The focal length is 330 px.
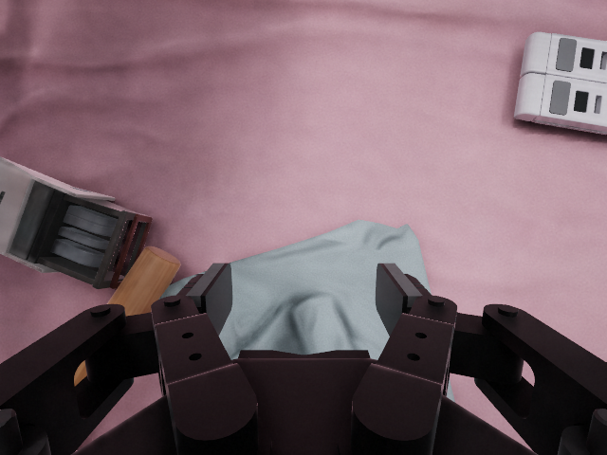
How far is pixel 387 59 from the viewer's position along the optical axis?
0.249 meters

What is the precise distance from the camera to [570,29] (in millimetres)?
244

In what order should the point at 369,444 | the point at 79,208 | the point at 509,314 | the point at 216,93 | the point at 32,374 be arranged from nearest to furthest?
the point at 369,444, the point at 32,374, the point at 509,314, the point at 79,208, the point at 216,93

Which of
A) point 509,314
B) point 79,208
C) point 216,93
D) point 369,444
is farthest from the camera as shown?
point 216,93

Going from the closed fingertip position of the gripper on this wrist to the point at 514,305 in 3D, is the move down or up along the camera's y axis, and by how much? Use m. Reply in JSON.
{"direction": "down", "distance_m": 0.029}

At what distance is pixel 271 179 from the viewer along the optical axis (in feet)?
0.804

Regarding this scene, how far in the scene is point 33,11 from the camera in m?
0.267

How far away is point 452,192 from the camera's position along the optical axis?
0.781 ft

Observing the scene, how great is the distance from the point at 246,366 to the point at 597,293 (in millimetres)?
267

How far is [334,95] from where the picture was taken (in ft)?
0.816

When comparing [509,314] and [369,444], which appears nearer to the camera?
[369,444]

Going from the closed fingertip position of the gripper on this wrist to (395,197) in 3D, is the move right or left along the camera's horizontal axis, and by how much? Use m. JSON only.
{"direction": "right", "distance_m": 0.067}

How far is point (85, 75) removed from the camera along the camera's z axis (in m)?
0.257

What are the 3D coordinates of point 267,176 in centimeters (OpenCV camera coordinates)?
(-2.7, -3.8, 24.5)

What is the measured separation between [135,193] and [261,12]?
172mm

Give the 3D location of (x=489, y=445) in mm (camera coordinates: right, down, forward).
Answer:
(30, 35, 52)

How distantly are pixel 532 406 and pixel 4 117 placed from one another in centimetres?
36.5

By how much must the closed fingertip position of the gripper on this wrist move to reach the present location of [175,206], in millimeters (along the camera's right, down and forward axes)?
(-96, -41, 101)

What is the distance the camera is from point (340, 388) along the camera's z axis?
6.5 centimetres

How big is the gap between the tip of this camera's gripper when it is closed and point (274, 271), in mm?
89

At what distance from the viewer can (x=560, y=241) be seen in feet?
0.760

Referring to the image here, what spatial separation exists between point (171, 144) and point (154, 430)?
23.2cm

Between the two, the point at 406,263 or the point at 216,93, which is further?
the point at 216,93

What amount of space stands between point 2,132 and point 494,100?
1.242ft

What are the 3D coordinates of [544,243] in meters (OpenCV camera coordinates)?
(0.171, 0.011, 0.232)

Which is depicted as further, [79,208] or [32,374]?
[79,208]

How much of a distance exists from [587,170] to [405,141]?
5.14 inches
